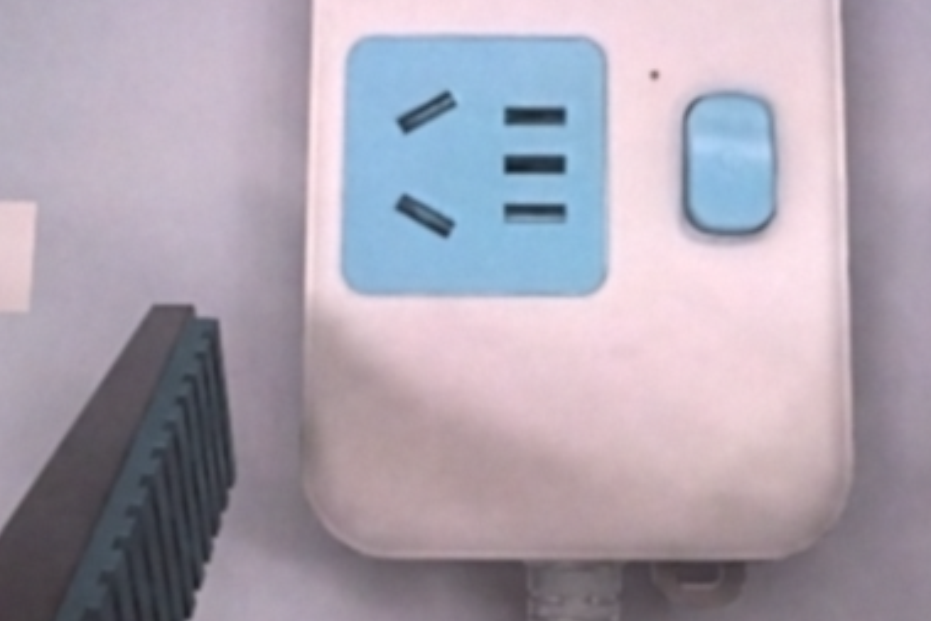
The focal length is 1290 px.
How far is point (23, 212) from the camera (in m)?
0.165
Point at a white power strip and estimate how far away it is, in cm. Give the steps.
Position in the image: (610, 67)
Endpoints: (307, 181), (846, 181)
Span in pixels = 846 - 307 = 539 px
Actual span ≈ 7.0 cm
Depth = focal length × actual span / span in pixels = 1290 × 7.0 / 539 = 16.8 cm
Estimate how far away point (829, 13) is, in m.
0.169
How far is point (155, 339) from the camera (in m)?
0.138
